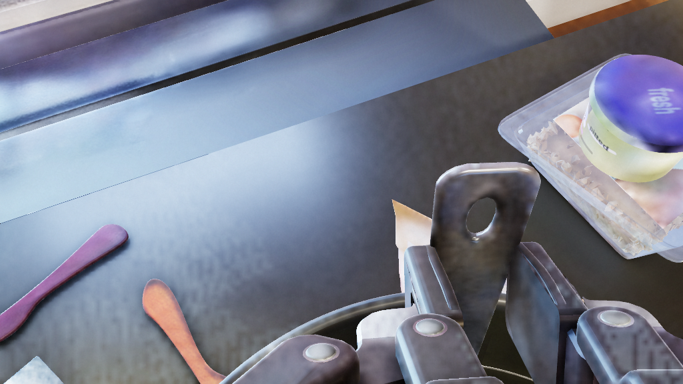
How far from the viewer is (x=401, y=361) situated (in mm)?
120

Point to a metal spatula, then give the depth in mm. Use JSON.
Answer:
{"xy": [486, 249], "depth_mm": 165}

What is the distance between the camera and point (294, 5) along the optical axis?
1212 mm

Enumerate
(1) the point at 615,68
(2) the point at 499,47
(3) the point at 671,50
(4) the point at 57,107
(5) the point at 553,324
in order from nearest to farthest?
1. (5) the point at 553,324
2. (1) the point at 615,68
3. (3) the point at 671,50
4. (4) the point at 57,107
5. (2) the point at 499,47

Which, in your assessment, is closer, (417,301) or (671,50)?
(417,301)

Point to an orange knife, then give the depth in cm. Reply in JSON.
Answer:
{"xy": [165, 311], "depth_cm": 60.9}

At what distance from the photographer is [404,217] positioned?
1.526 ft

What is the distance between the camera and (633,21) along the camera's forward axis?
793mm

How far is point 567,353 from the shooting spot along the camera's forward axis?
0.441 ft

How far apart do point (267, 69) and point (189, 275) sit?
573 millimetres

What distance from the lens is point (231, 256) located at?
64.1 cm

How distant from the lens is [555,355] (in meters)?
0.137

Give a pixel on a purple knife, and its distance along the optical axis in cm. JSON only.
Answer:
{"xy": [101, 247], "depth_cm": 63.7}

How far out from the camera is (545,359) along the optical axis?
0.143m

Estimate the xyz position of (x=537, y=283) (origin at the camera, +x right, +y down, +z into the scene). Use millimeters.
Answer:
(39, 18, 147)

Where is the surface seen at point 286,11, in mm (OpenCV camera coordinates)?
(-89, -290, 1204)

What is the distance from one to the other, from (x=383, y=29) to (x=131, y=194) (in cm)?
63.3

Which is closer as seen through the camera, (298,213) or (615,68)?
(615,68)

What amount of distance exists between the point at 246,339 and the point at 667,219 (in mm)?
351

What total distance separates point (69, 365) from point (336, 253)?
9.15 inches
